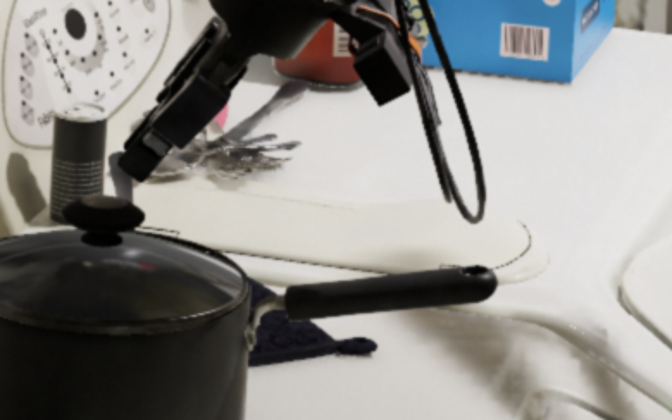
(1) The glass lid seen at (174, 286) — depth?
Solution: About 7.9ft
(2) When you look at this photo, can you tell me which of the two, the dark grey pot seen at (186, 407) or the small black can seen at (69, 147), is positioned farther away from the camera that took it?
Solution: The small black can
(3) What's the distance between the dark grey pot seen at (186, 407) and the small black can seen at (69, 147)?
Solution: About 1.6ft
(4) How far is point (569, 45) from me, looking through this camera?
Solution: About 10.5ft
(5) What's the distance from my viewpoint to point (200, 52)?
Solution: About 8.2ft
